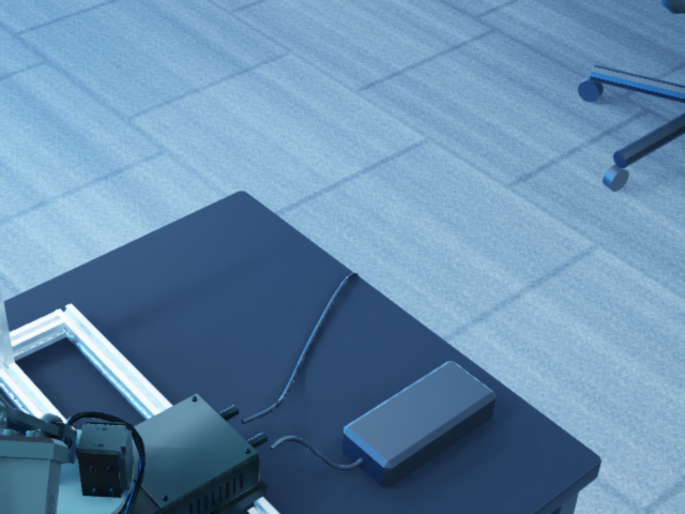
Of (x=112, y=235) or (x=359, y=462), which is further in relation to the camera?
(x=112, y=235)

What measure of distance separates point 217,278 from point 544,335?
117.7 cm

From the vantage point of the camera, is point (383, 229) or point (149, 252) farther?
point (383, 229)

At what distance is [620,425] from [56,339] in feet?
4.101

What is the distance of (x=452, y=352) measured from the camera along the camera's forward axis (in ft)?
3.988

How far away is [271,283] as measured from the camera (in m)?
1.287

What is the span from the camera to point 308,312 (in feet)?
4.116

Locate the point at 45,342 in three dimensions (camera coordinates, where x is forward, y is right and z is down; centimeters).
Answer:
(119.6, -28.7, 8.2)

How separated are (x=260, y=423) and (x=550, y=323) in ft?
4.337

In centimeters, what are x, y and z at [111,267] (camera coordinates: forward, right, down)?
(129.8, -24.2, 1.1)

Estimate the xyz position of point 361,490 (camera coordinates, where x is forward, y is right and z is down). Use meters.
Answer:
(1.077, 0.016, 0.204)

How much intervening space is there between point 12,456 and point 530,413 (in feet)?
2.052

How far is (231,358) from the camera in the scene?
47.20 inches

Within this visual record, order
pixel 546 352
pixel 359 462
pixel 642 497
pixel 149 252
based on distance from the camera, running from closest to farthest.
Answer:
1. pixel 359 462
2. pixel 149 252
3. pixel 642 497
4. pixel 546 352

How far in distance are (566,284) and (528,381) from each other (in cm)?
29.7

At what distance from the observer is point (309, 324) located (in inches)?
48.80

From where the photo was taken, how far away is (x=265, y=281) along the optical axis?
4.231 feet

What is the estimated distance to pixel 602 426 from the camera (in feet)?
7.102

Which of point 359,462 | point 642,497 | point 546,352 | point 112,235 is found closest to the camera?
point 359,462

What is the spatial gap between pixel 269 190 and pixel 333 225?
183 mm

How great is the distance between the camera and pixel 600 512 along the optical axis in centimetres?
201.7

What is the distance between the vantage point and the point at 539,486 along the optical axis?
108.8 cm
